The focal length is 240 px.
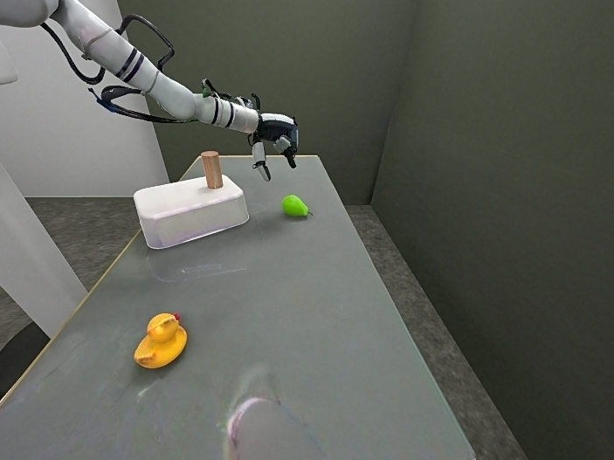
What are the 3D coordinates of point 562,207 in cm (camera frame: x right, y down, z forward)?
(81.5, -7.5, 75.5)

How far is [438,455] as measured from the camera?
31.3cm

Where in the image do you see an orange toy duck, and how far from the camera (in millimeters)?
[166, 336], 370 millimeters

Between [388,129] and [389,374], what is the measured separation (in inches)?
81.19

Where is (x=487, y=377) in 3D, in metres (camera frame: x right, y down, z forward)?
(0.796, 0.645, 1.074)

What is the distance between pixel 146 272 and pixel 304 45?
1.82m

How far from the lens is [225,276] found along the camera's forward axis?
545mm

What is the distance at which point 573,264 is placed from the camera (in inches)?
28.97

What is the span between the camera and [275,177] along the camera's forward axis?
3.333 feet

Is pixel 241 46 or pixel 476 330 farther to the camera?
pixel 241 46

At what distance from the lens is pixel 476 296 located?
1.12 metres

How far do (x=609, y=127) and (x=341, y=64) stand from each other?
1559 mm

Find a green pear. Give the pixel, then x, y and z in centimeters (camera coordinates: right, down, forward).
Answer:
(292, 207), at (-4.5, -7.2, 72.9)

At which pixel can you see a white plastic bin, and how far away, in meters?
(191, 219), 0.623 meters

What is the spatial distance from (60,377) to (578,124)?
1.34 meters

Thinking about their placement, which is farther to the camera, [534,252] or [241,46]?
[241,46]

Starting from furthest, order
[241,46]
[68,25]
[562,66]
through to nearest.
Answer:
[241,46] → [562,66] → [68,25]

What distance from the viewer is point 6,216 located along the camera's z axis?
0.66m

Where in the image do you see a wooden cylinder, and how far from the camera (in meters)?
(215, 169), 0.668 meters

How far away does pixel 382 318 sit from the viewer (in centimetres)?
47.2

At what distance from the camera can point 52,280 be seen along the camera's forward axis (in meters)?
0.80
